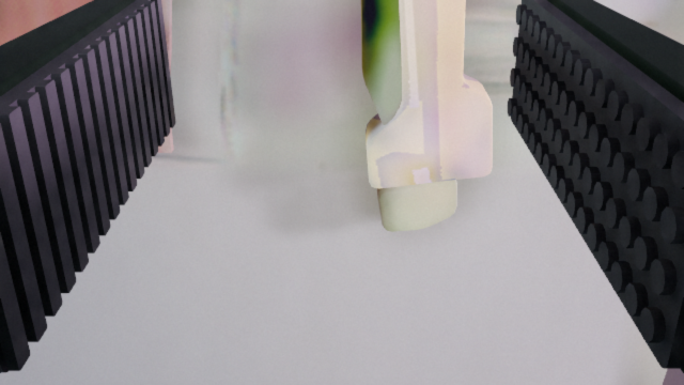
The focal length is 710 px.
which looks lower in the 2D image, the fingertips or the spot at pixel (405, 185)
The spot at pixel (405, 185)
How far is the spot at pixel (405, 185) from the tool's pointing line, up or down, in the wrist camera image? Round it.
Down by 2 in
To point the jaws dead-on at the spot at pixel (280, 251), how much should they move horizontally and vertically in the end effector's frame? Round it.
Left by 1 in and down by 4 in
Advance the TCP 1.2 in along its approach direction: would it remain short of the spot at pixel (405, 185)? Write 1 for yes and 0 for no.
1
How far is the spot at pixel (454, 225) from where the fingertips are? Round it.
5 in
